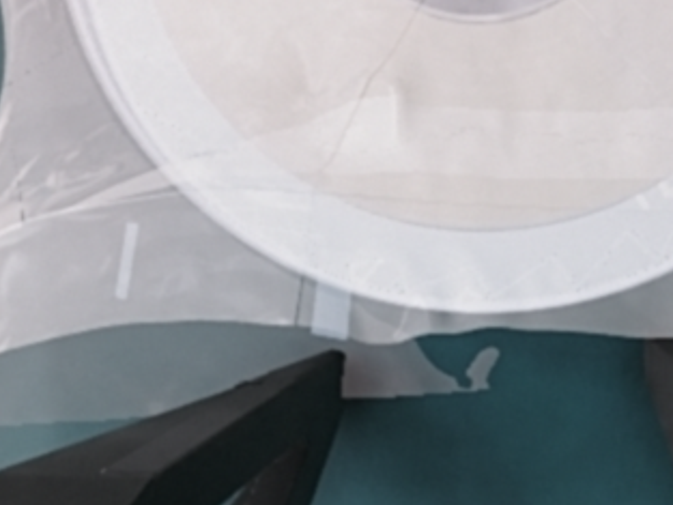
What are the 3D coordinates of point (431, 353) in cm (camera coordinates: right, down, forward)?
(2.1, 2.2, 16.6)

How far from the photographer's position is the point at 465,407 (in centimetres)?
16.4

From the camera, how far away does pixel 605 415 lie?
157 mm

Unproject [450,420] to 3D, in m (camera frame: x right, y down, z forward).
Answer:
(0.025, 0.037, 0.164)

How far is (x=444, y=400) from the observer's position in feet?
0.54

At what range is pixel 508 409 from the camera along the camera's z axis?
16.2 centimetres

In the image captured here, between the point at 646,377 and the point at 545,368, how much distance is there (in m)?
0.02

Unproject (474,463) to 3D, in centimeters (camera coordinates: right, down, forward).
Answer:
(3.0, 4.6, 16.3)

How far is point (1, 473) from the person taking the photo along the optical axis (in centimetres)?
10.4

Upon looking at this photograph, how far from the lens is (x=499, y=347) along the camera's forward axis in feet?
0.53

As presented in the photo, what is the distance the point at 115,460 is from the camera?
0.11 metres

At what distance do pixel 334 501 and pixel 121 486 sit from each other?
8.1 centimetres

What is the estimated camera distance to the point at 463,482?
163 mm

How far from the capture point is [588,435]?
157mm

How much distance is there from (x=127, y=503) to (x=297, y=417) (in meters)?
0.05
